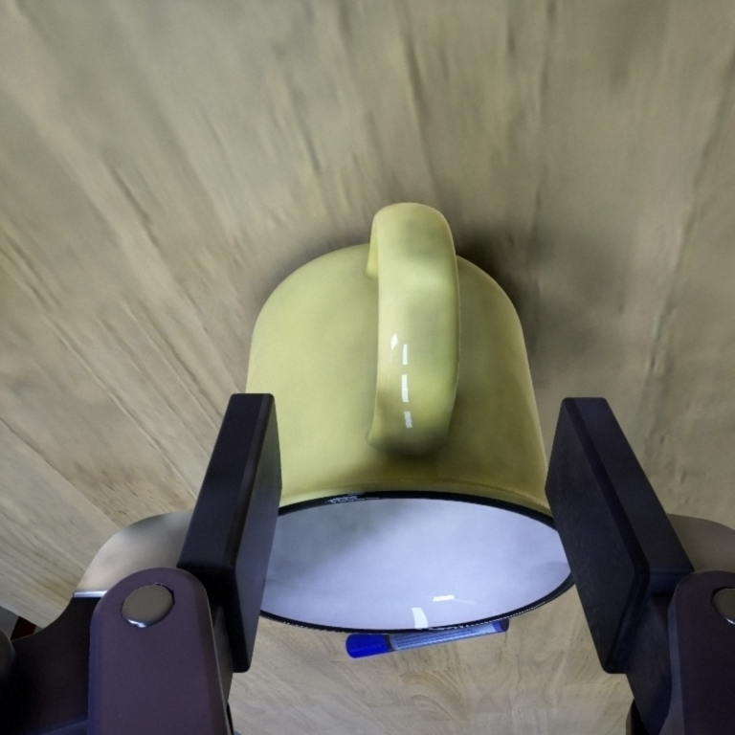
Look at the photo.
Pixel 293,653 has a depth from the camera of 54 cm.
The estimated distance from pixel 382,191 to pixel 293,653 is 47 cm.
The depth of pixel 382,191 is 18 cm.
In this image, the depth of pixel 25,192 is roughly 18 cm.
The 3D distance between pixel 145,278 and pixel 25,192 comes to 4 cm.
